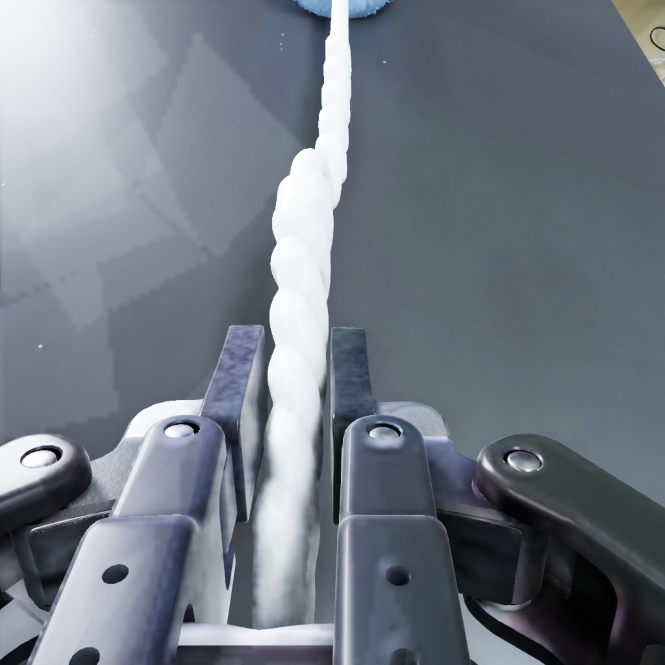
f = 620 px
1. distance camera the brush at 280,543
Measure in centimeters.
9.1 centimeters
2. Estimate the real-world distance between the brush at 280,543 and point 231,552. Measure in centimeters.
1.2 centimeters
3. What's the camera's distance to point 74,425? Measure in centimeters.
16.4 centimeters
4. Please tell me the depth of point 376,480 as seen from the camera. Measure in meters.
0.079 meters
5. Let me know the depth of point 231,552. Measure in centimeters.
9.9 centimeters
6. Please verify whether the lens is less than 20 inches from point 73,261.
Yes
